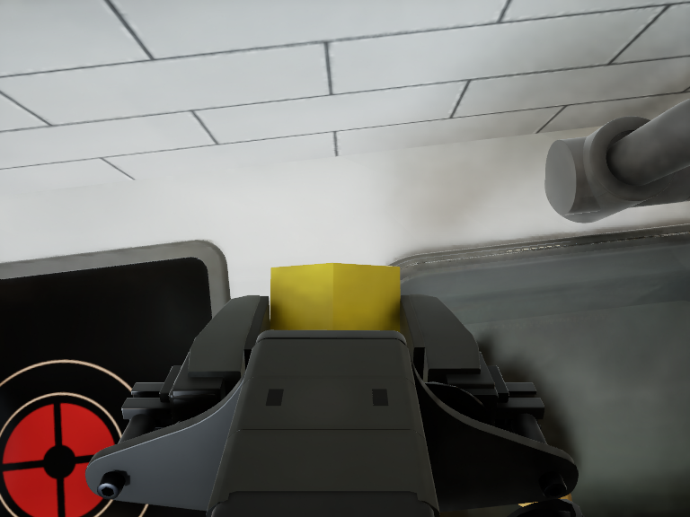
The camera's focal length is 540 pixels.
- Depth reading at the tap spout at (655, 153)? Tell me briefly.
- It's roughly 7.2 inches from the lens.
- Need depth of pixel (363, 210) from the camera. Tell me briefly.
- It's about 10.2 inches away.
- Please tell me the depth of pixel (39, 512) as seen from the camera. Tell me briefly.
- It's about 9.6 inches away.
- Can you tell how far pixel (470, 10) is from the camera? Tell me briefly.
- Somewhere near 5.7 inches.
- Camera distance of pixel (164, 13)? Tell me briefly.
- Estimated at 5.2 inches.
